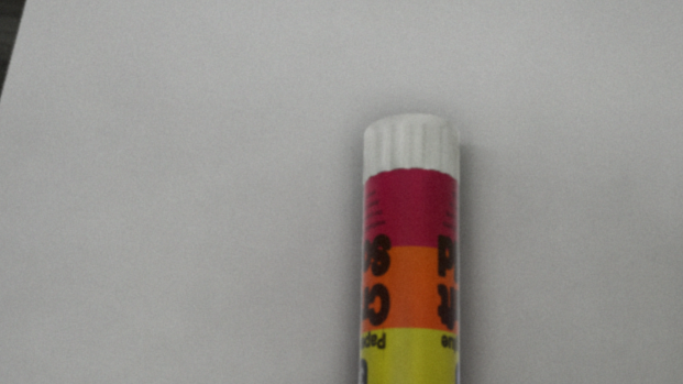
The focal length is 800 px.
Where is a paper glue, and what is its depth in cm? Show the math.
Location: (392, 322)
Edge pixels: (362, 260), (458, 260)
Apparent size = 458 − 362 = 96 px
Real size ≈ 2.8 cm
Distance from the camera = focal length × real size / apparent size = 800 × 2.8 / 96 = 23.3 cm
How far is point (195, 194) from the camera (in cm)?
26.0
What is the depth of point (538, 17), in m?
0.280
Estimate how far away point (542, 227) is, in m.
0.264
